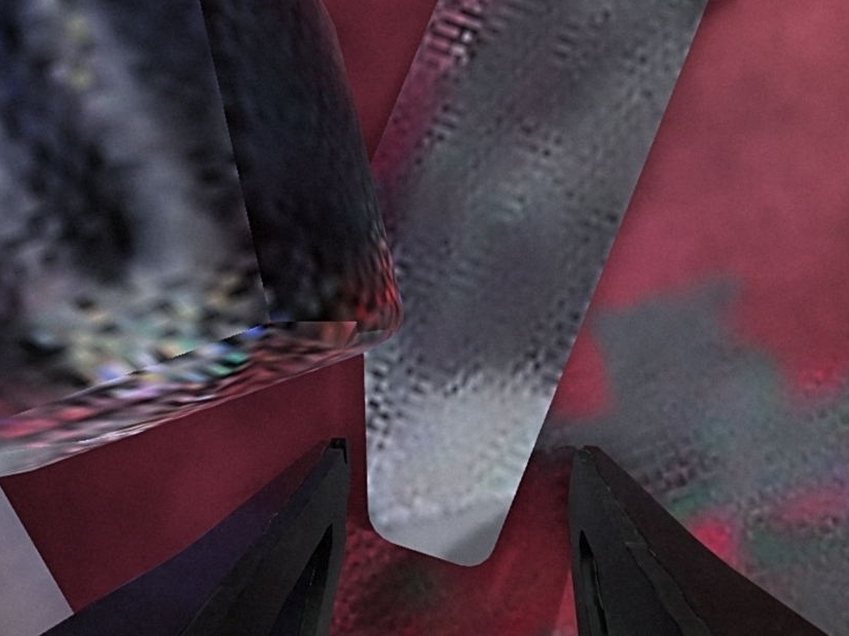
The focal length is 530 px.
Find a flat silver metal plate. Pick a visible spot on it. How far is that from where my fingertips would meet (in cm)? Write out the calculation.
Where the fingertips would meet: at (457, 471), depth ≈ 9.6 cm
Flat silver metal plate: at (552, 32), depth ≈ 8.7 cm
Ahead = object depth − fingertip depth = 8.7 − 9.6 = -0.9 cm
Right of the fingertips ≈ 1.5 cm
Down from the fingertips ≈ -7.6 cm
Straight-line distance = √(ahead² + right² + down²) = √((-0.9)² + 1.5² + (-7.6)²) = 7.8 cm
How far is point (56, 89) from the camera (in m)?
0.036
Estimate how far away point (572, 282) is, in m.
0.086
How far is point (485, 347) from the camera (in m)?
0.087
